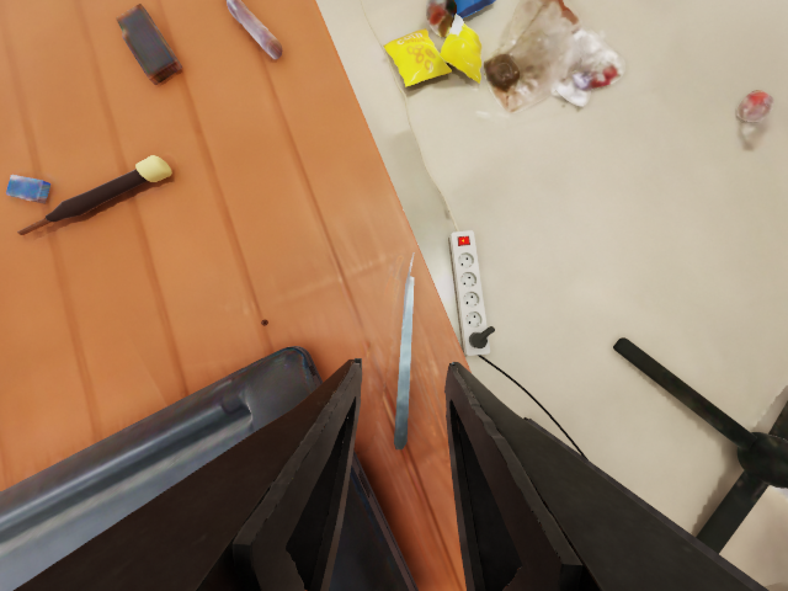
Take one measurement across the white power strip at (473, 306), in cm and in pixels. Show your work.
Physical size: about 29.6 cm
Edge pixels: (464, 231), (480, 354)
Size in pixels = sqrt((480 - 464)^2 + (354 - 231)^2) = 124 px
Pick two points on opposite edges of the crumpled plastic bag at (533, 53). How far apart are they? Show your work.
Physical size: about 19.9 cm
Edge pixels: (507, 38), (567, 73)
Size in pixels = sqrt((567 - 507)^2 + (73 - 38)^2) = 69 px
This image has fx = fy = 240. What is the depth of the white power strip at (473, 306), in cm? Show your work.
Distance from the camera = focal length * physical size / size in pixels = 240 * 29.6 / 124 = 57.3 cm
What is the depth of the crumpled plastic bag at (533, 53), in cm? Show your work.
Distance from the camera = focal length * physical size / size in pixels = 240 * 19.9 / 69 = 69.2 cm
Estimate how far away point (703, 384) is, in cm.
56.4
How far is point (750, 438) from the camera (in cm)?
50.4
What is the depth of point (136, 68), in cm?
17.6
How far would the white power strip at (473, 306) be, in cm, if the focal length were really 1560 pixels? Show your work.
Distance from the camera = focal length * physical size / size in pixels = 1560 * 29.6 / 124 = 372.4 cm
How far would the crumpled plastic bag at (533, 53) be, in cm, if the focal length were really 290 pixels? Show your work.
Distance from the camera = focal length * physical size / size in pixels = 290 * 19.9 / 69 = 83.6 cm
